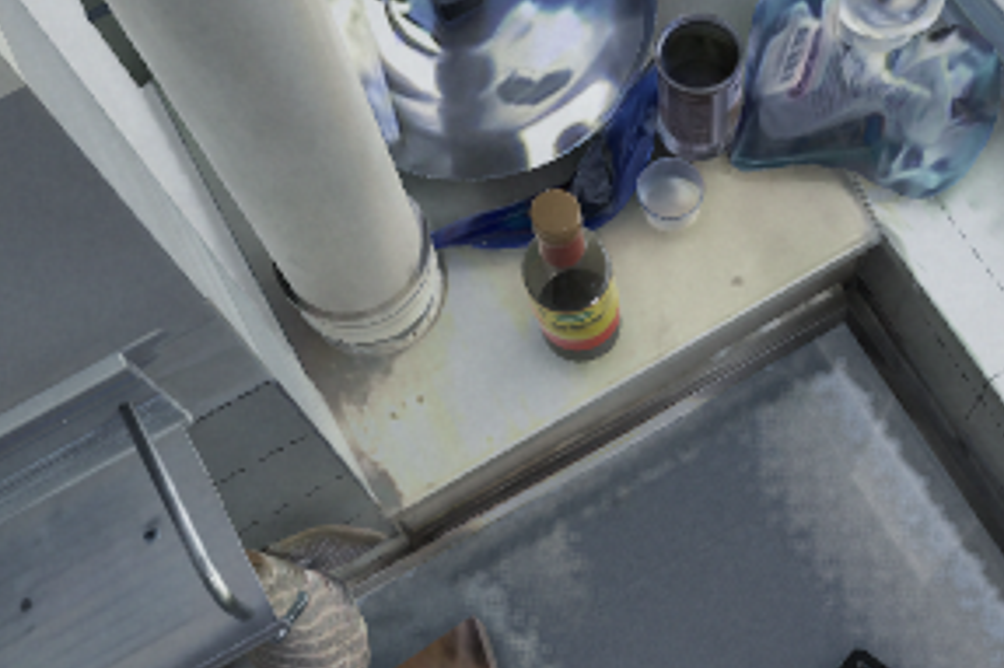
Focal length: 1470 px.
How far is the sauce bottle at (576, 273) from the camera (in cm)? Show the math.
Physical size ≈ 5.9 cm
Edges: (525, 286), (611, 265)
Size in pixels = √((611 − 525)² + (286 − 265)²) = 89 px
Distance = focal length × physical size ÷ size in pixels = 1470 × 5.9 ÷ 89 = 97.4 cm
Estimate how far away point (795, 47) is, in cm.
110.9
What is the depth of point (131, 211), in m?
0.58
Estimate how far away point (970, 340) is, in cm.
108.8
